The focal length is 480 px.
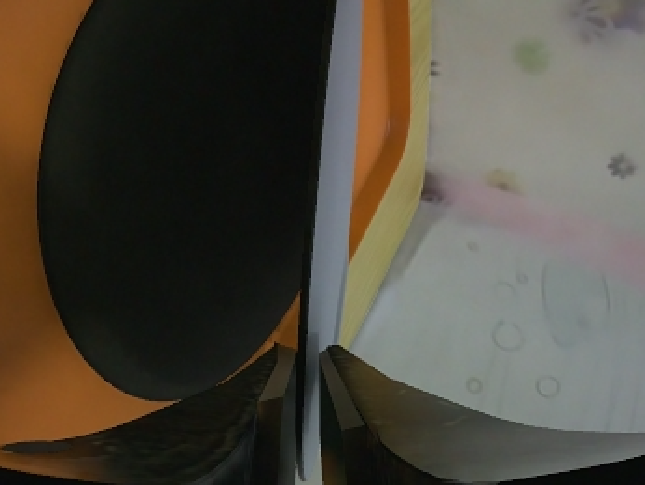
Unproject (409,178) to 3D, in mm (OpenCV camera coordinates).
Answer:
(76, -57, 418)

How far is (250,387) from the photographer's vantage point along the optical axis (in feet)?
0.198

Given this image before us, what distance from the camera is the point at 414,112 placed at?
0.374 m

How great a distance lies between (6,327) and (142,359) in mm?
52

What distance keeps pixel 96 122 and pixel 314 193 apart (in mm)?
58

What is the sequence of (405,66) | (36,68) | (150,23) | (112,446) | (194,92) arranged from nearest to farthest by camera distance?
(112,446), (36,68), (150,23), (194,92), (405,66)

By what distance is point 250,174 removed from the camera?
165mm

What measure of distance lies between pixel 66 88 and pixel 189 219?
0.199 ft

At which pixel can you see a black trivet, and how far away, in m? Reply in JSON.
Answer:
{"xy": [321, 140], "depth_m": 0.072}

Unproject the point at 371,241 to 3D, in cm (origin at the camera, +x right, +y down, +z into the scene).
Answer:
(3.7, -0.1, 36.1)

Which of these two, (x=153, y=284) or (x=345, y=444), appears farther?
(x=153, y=284)

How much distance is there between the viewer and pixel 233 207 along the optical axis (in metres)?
0.161

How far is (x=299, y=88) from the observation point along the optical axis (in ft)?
0.586

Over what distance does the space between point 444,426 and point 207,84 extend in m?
0.116

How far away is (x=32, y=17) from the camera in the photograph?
0.244 ft

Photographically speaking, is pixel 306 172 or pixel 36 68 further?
pixel 306 172

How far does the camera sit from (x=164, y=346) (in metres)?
0.145

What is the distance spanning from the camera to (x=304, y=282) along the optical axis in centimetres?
7.4
